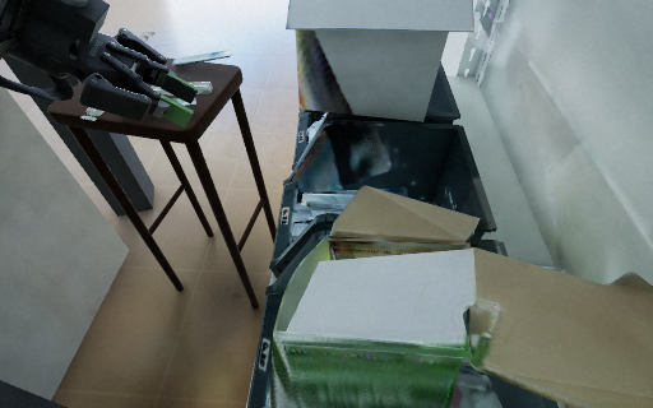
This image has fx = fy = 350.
[request] Would the spot at pixel <348, 14> be more than 50 cm from the camera in this shot?
[reply] No.
[request] Would the blue medical packet seen at <227, 54> be more than 150 cm from the camera in this shot?
[reply] No.
[request] Would the stool seen at <174, 133> be more than 100 cm from the camera in this shot?
[reply] No.
[request] Would the spot at pixel <217, 55> be more than 100 cm from the camera in this shot?
[reply] No.
[request] Would the spot at pixel <193, 134> be more than 100 cm from the camera in this shot?
[reply] No.
[request] Would the spot at pixel <360, 115> be more than 18 cm from the camera in this shot?
[reply] Yes.
